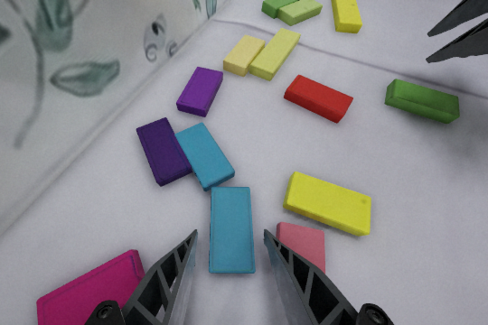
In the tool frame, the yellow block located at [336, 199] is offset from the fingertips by 8.2 centimetres right, 1.8 centimetres up and 2.1 centimetres forward.
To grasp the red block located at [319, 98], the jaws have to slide right.
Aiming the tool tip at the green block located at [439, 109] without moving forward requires 20.9 centimetres right and 8.2 centimetres up.
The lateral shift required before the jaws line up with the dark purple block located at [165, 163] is 5.3 centimetres left.
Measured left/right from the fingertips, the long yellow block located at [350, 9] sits 18.1 centimetres right.
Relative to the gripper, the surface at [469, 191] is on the right.
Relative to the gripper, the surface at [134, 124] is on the left.
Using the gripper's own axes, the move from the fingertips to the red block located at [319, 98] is 9.4 centimetres right, 9.2 centimetres up and 9.5 centimetres forward.
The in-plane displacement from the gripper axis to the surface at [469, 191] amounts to 20.4 centimetres right and 1.7 centimetres up.
